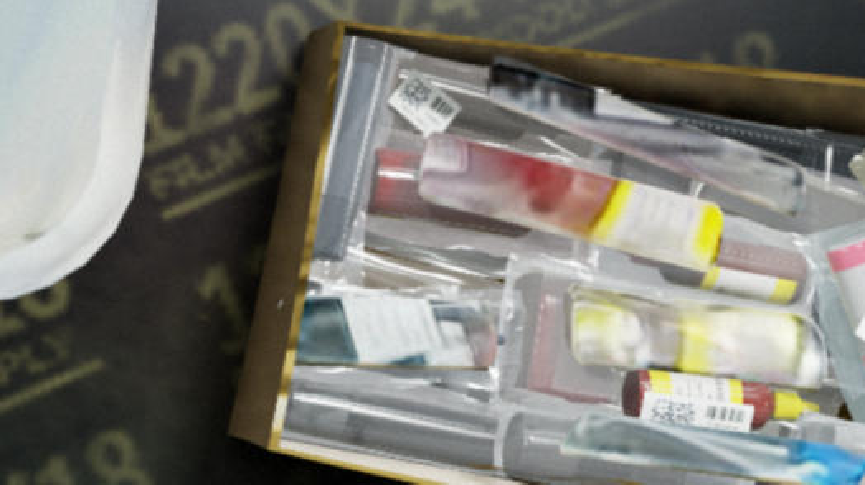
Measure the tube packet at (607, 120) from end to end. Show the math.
Physical size ≈ 14.8 cm
Edges: (488, 75), (805, 195)
Size in the image = √((805 − 488)² + (195 − 75)²) = 339 px
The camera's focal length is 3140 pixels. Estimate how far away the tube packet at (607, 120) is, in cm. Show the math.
Distance = focal length × physical size / size in the image = 3140 × 14.8 / 339 = 137.1 cm
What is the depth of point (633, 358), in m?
1.358
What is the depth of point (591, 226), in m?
1.334
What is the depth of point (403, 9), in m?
1.415
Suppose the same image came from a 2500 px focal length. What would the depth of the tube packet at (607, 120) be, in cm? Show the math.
Distance = focal length × physical size / size in the image = 2500 × 14.8 / 339 = 109.1 cm
